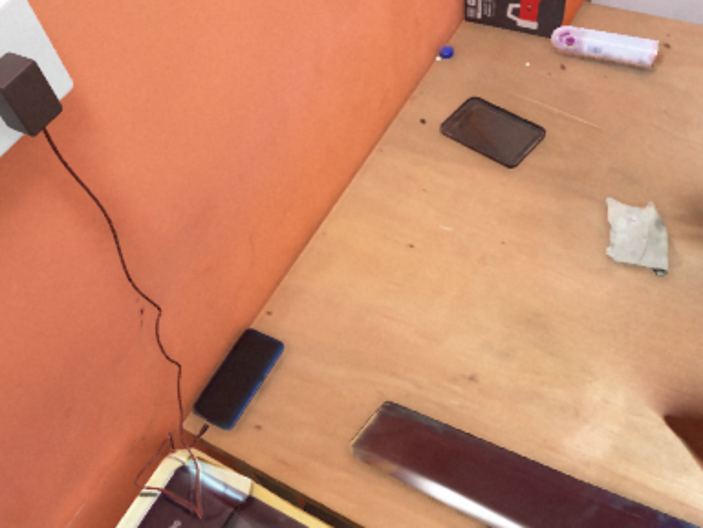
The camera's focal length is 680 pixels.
Q1. Estimate the distance from the camera to the point at (x=75, y=87). (Unit: cm) Round it.
A1. 65

Q2. Find how much deeper the white cylindrical container located at (x=634, y=55) is than the black phone located at (x=226, y=396) in this image. (Unit: cm) Round it.
A2. 30

Q3. Depth comparison between the off-white cloth located at (x=643, y=237) and the point at (x=288, y=472): which is farther?
A3. off-white cloth located at (x=643, y=237)

Q4. Depth of the long dark maroon slab located at (x=529, y=499) from the viewer, in cm? Round it.
A4. 91

